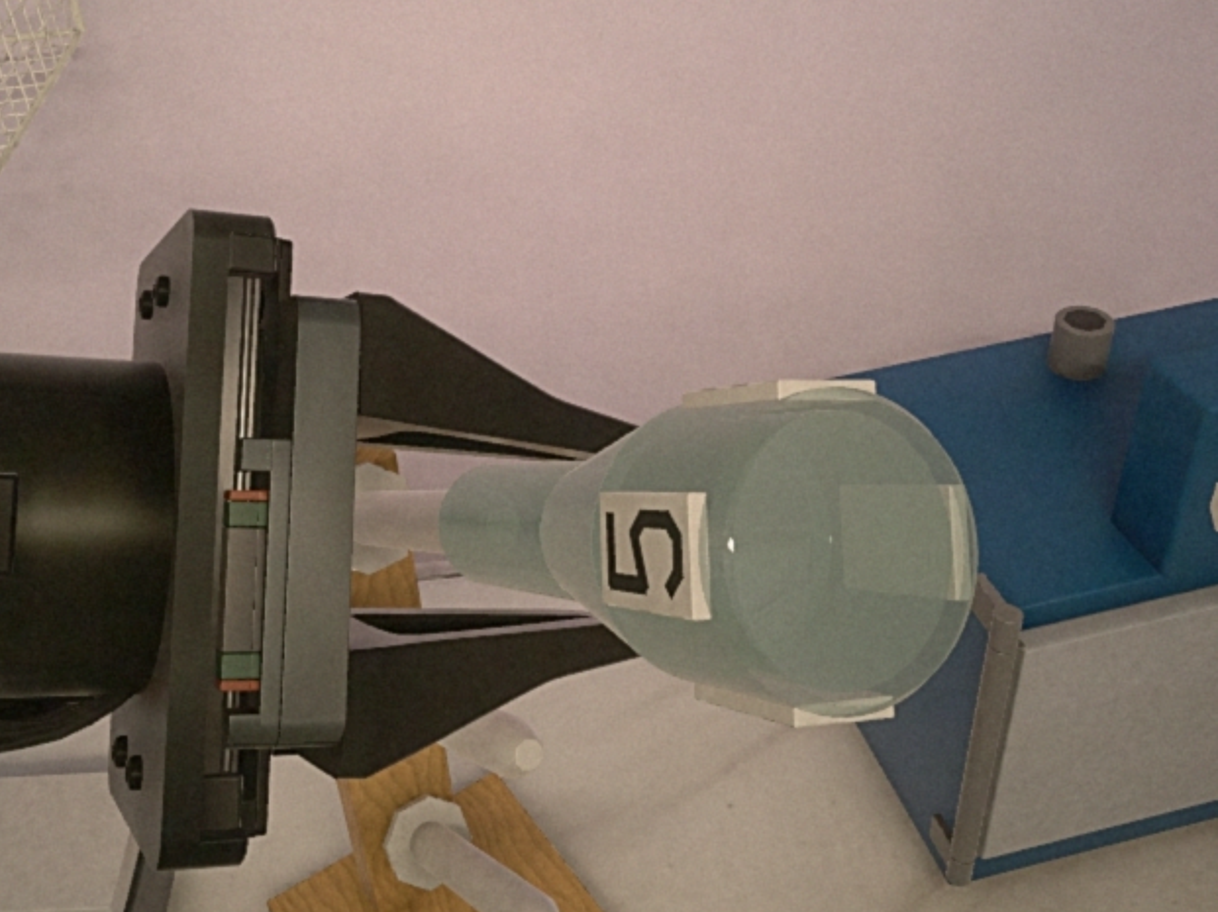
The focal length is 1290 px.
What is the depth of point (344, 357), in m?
0.206
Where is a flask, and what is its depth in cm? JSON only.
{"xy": [826, 595], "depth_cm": 17.5}
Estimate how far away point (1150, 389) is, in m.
0.417
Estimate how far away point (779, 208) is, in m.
0.606
